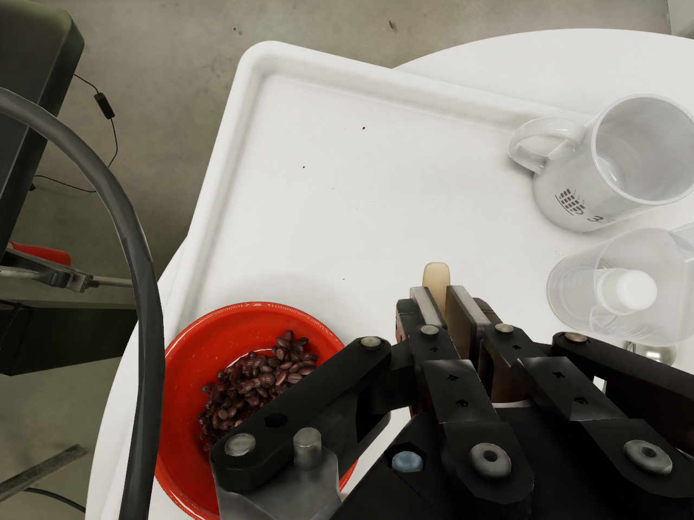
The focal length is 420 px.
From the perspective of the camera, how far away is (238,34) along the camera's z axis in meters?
1.195

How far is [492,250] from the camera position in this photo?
0.374 m

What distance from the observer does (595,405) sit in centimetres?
8.5

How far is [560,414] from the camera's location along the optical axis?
0.083 meters

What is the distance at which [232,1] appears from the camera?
120.8cm

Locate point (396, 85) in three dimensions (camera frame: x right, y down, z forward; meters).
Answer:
(0.044, -0.155, 0.372)

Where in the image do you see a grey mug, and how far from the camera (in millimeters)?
(606,153), 373 millimeters

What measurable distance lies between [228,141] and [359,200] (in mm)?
125

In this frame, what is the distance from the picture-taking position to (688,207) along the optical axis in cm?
38.0

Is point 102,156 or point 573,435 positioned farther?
point 102,156

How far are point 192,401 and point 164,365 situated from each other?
290mm

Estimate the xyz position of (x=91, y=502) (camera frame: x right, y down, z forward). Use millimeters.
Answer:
(-215, 204, 352)

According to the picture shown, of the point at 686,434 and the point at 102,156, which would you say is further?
the point at 102,156

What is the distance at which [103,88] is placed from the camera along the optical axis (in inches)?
46.19

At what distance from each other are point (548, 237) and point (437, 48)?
100.3 cm

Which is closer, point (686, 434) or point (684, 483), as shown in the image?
point (684, 483)

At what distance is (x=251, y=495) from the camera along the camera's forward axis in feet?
0.259

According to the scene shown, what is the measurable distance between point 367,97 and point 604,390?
0.342 metres
